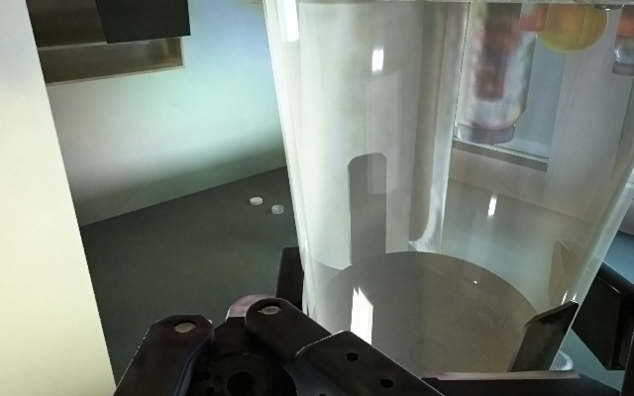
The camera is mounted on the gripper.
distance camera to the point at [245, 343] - 0.1 m
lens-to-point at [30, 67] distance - 1.4 m
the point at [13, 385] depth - 1.7 m
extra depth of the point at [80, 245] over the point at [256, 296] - 1.5 m
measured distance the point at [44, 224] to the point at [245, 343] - 1.7 m
